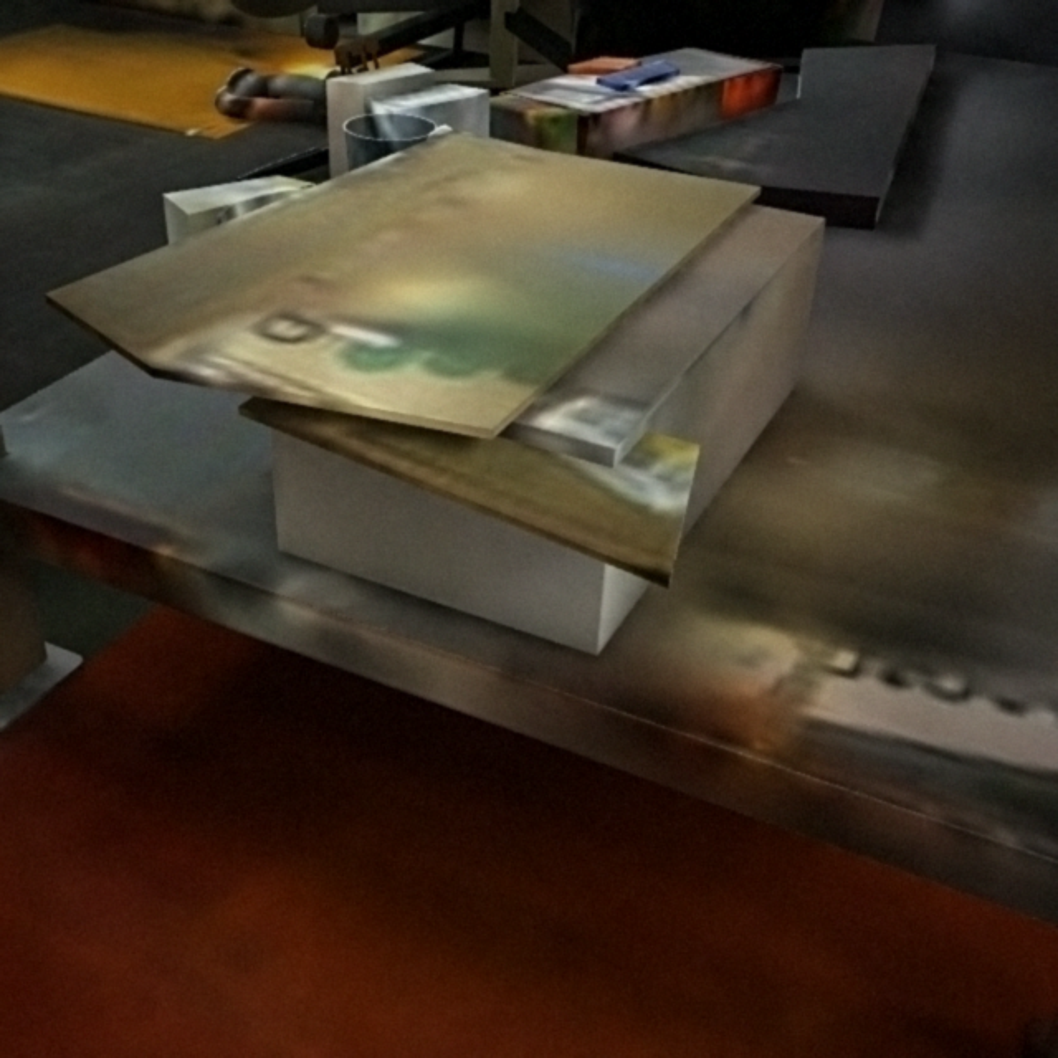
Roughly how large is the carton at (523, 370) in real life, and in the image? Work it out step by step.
True size ≈ 35.3 cm
Edges: (158, 248), (751, 446)
Size in the image = √((751 - 158)² + (446 - 248)²) = 625 px
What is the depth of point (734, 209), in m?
0.825
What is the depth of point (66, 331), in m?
1.283
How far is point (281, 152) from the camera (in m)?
1.773
